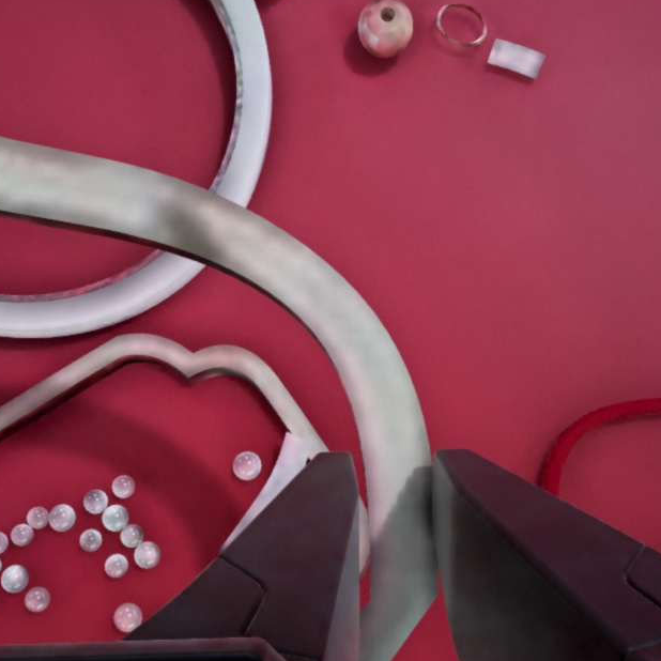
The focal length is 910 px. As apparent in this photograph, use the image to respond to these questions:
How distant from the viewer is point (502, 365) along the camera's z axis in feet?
0.541

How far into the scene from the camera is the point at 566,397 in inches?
6.46

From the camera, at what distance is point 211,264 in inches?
4.52

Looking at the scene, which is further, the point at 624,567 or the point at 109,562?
the point at 109,562

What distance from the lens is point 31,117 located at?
0.567ft

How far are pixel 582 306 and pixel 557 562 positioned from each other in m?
0.101

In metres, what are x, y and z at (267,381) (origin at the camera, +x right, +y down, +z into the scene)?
(-0.011, 0.009, 0.160)

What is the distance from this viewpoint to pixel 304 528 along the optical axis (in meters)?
0.081

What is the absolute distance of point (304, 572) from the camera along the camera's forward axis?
0.235ft

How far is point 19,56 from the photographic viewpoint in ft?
0.576

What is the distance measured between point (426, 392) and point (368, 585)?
0.035 m

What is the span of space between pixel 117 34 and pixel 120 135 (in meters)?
0.021

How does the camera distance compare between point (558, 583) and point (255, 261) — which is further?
point (255, 261)

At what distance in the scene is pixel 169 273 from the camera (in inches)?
6.32

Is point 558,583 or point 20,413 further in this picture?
point 20,413

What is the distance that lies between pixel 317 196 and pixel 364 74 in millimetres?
27

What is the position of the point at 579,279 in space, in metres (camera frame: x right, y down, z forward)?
(0.046, -0.009, 0.169)
